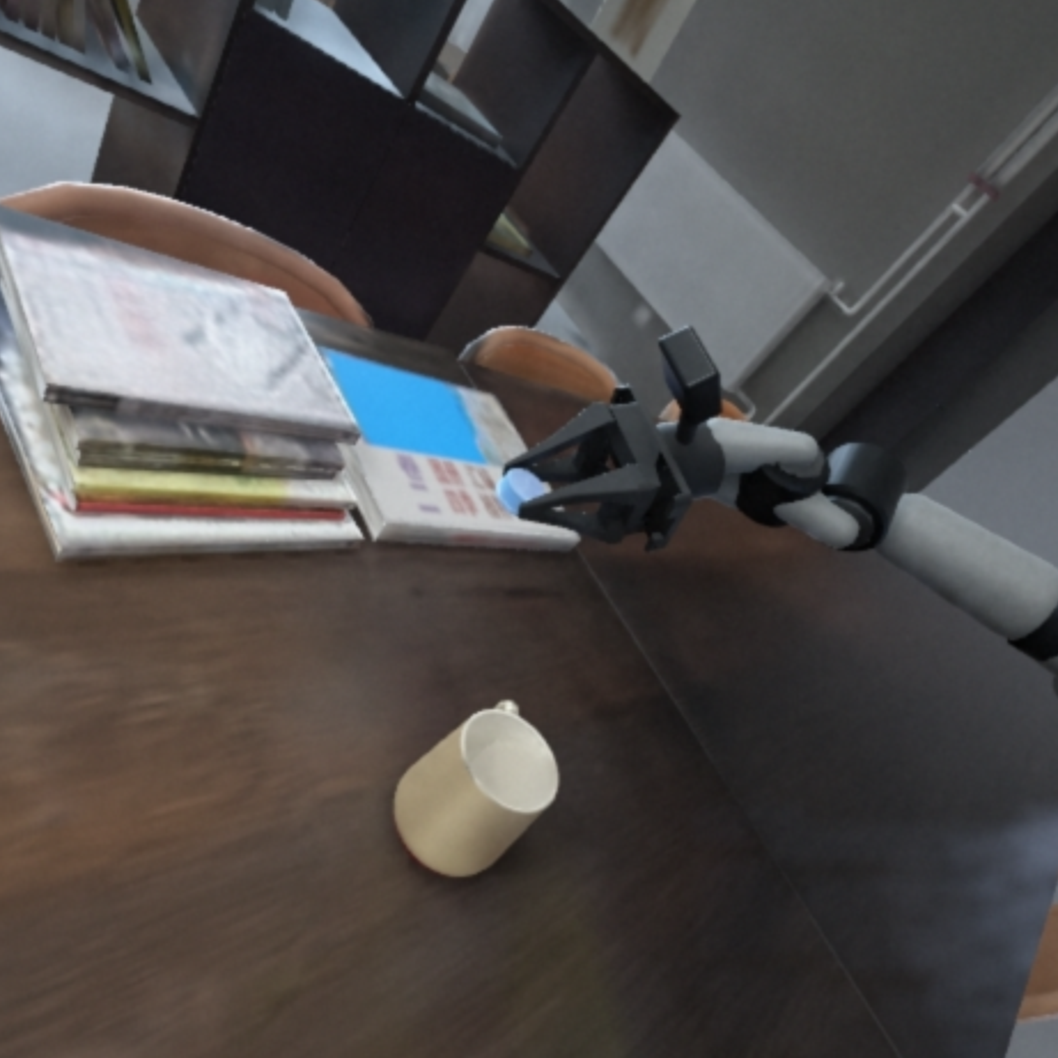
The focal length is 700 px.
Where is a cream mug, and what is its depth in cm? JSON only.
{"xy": [450, 829], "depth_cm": 46.5}
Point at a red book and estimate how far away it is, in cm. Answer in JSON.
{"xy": [111, 503], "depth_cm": 50.1}
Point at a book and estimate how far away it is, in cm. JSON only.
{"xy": [191, 333], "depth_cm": 59.7}
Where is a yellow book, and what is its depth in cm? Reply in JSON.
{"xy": [104, 480], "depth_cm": 49.6}
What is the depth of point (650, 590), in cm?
97.6
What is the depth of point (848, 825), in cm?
89.0
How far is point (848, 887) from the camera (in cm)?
80.0
